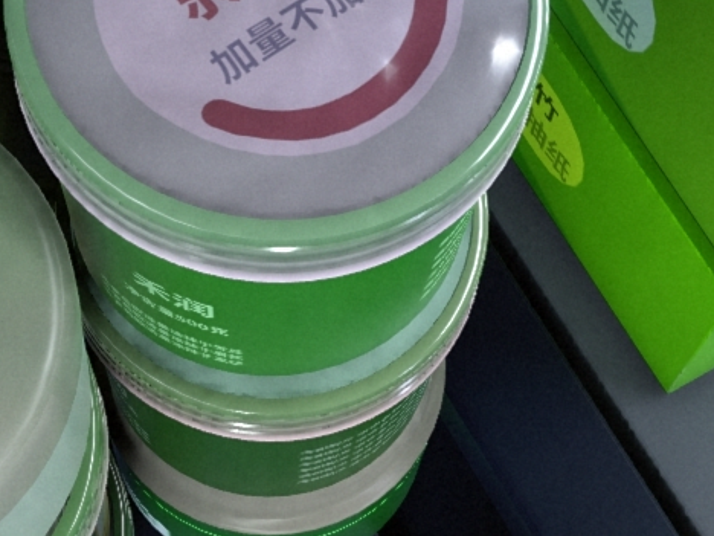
1. Looking at this photo, what's the depth of pixel x=255, y=264?
0.320 m
2. How far away from the viewer does pixel x=569, y=32 sit?
0.510 m
3. Is it pixel x=70, y=535 or pixel x=324, y=95 that's closer to the camera?
pixel x=324, y=95
4. what depth is pixel x=612, y=19 at
0.480 m
5. Could you estimate how far pixel x=565, y=213 is from the camera?
0.567 m
